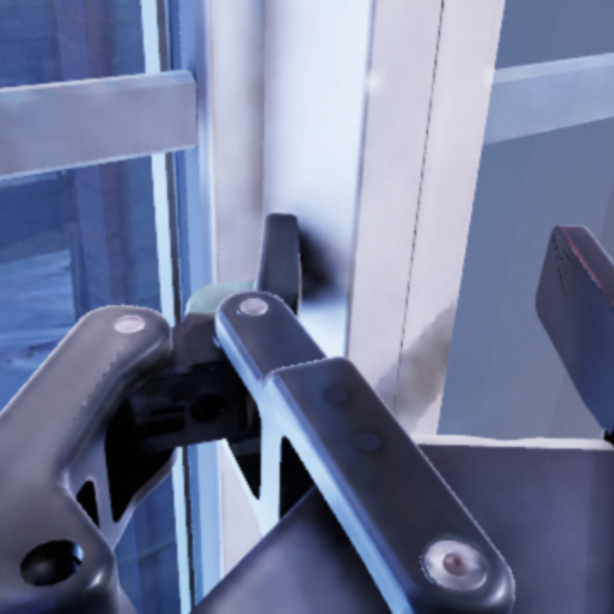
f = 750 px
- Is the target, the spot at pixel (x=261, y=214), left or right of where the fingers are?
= left
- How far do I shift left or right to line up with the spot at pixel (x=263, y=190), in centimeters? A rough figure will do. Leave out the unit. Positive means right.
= -3
